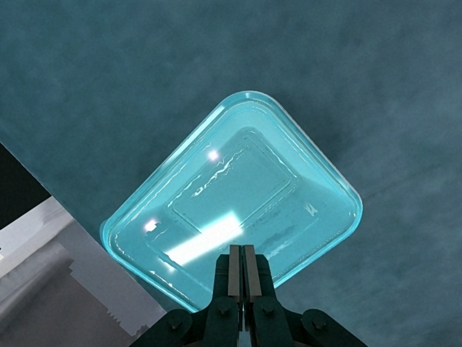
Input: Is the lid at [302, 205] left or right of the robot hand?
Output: Right.
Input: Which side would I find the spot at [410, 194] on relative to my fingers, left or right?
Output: Right.
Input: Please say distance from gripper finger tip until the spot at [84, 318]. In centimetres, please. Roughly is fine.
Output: 36 centimetres.
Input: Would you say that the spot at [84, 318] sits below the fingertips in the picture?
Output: Yes.
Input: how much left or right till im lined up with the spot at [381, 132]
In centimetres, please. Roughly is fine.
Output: 11 centimetres right.
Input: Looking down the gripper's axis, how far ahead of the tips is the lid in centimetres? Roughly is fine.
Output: 2 centimetres.
